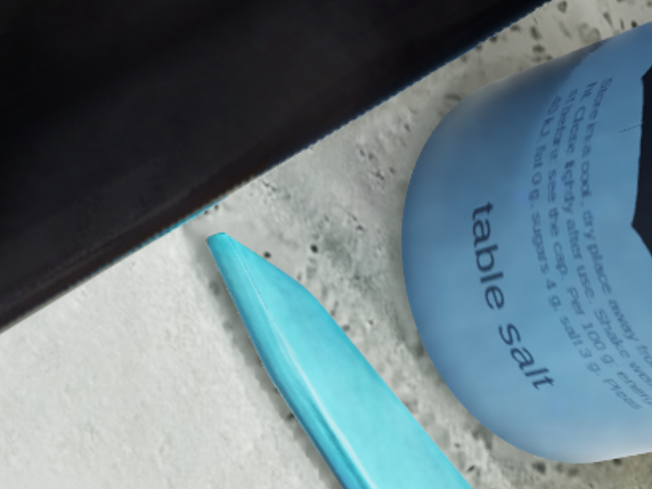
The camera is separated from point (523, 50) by 24 in.
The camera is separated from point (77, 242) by 19 in.
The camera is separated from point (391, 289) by 23 in.
